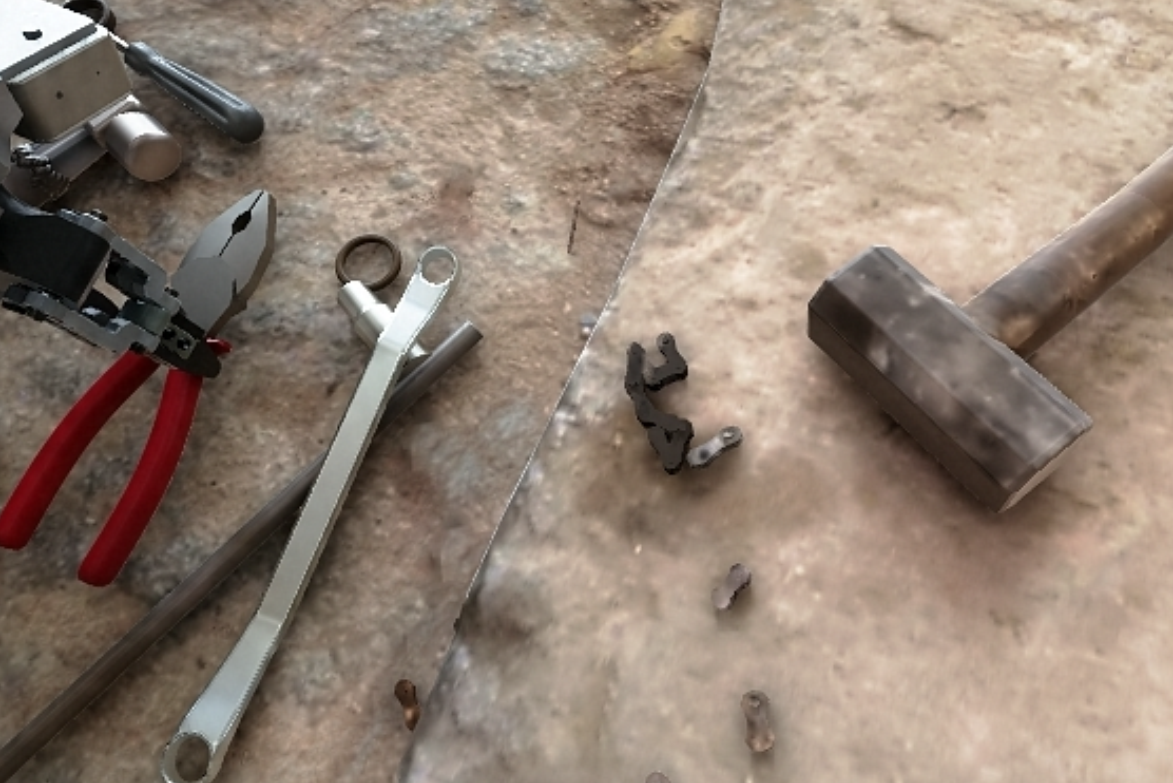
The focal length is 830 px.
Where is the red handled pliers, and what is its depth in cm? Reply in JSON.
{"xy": [233, 273], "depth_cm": 40.1}
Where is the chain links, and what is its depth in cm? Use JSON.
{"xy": [678, 429], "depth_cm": 34.0}
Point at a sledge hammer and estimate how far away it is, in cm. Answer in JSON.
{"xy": [973, 353], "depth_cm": 30.5}
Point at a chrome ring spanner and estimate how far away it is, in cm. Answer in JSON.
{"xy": [268, 621], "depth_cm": 36.4}
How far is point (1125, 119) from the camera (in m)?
0.40
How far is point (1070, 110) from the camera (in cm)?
39.9
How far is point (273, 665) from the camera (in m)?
0.37
